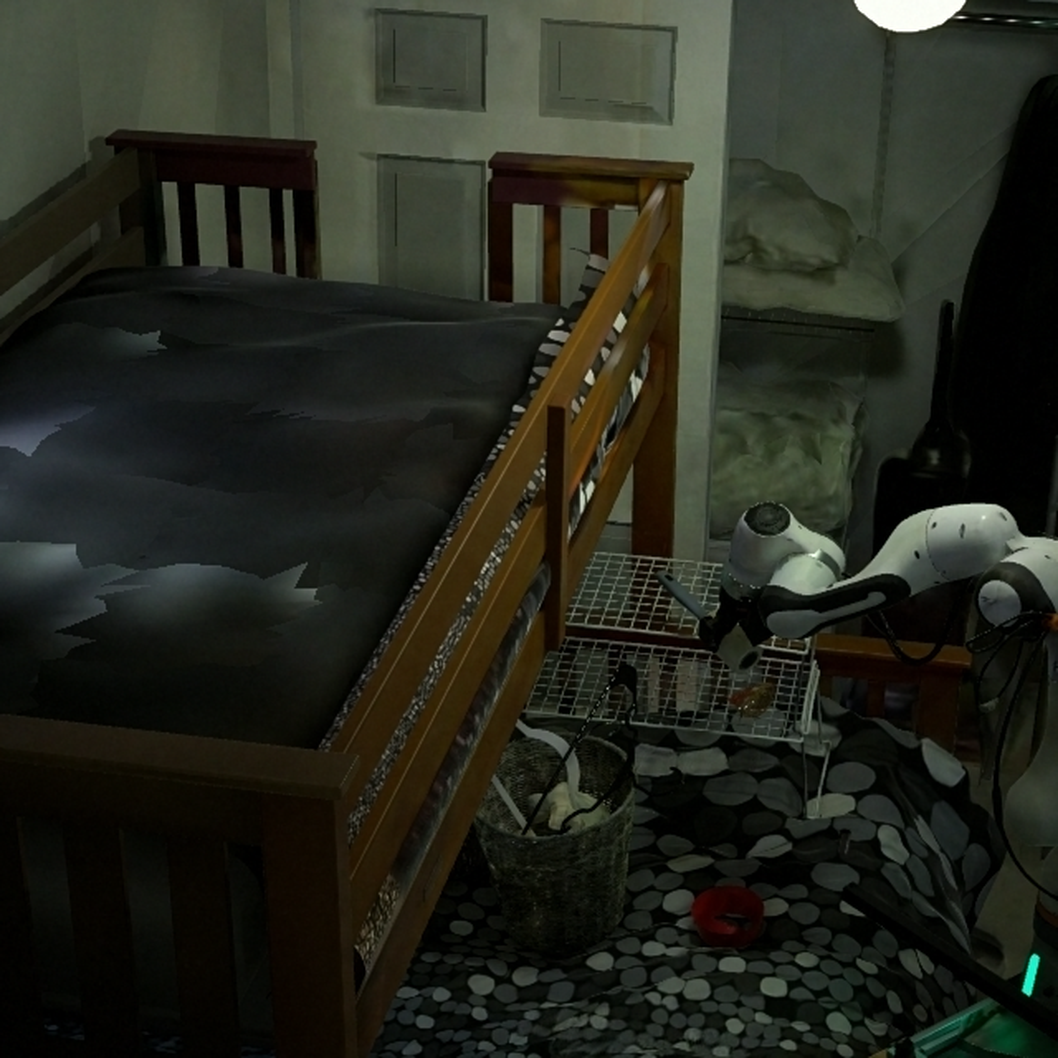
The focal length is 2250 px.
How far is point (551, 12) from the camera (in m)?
4.666
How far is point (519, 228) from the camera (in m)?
4.880
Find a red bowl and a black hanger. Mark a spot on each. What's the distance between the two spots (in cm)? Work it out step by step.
Red bowl: at (724, 938), depth ≈ 361.0 cm
Black hanger: at (627, 678), depth ≈ 374.1 cm
Gap in the image plane ≈ 43.4 cm
Depth gap = 374.1 - 361.0 = 13.1 cm
Distance = √(gap in the image plane² + depth gap²) = √(43.4² + 13.1²) = 45.3 cm
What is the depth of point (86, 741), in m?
2.172
